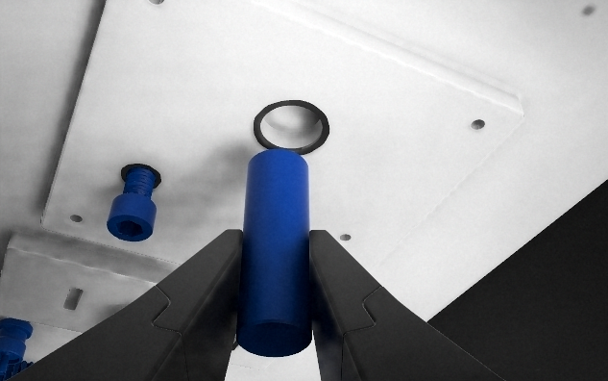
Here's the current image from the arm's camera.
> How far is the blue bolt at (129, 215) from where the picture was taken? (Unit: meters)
~0.176 meters
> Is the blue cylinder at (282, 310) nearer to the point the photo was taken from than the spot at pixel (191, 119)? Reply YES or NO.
YES
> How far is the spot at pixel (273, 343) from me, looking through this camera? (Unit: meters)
~0.138 meters
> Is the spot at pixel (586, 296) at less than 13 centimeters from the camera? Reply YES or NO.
NO
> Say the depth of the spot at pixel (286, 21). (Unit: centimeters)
~15.2 centimeters
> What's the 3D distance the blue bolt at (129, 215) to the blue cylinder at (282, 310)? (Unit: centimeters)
~6.4 centimeters
